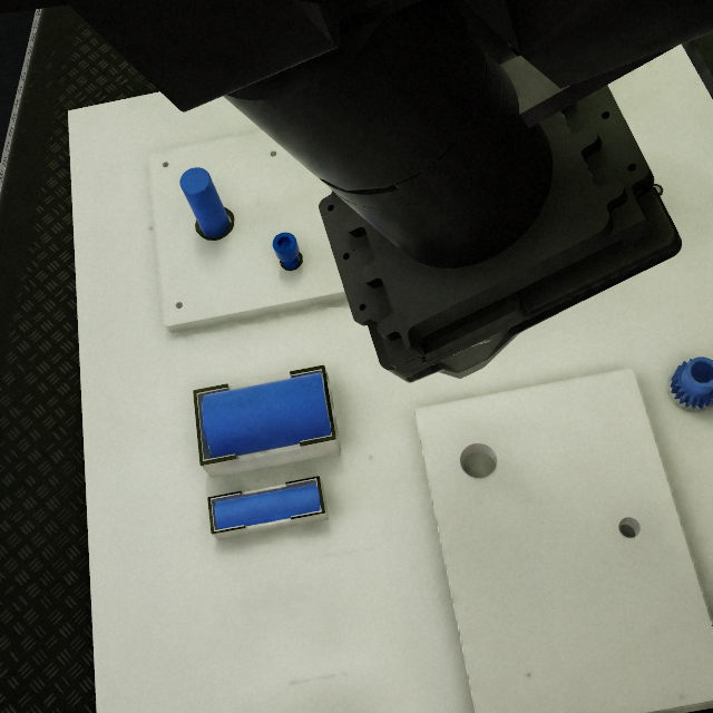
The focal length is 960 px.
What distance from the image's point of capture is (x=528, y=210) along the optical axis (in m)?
0.278

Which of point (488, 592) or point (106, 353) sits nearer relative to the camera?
point (488, 592)

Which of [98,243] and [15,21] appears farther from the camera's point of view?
[15,21]

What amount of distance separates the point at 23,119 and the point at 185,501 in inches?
10.60

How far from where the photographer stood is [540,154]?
27.5cm

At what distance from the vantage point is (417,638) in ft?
1.416

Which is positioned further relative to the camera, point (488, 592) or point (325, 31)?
point (488, 592)

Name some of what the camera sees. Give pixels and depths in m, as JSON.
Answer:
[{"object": "blue peg", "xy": [208, 198], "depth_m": 0.487}, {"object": "small blue cylinder", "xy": [286, 250], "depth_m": 0.487}]

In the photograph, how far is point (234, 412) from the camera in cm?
44.9

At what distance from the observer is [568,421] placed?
45.0 cm

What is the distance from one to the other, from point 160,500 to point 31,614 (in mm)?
81

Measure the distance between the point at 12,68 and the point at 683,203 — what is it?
611mm

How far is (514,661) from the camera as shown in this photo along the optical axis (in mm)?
411

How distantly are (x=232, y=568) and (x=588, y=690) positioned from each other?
0.168 metres

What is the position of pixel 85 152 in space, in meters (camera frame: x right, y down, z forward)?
(-0.158, -0.119, 0.559)

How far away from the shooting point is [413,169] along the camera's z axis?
23.7 cm

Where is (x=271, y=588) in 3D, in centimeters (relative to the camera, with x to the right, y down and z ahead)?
(-4.0, 10.8, 44.8)

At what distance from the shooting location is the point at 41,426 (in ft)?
1.636
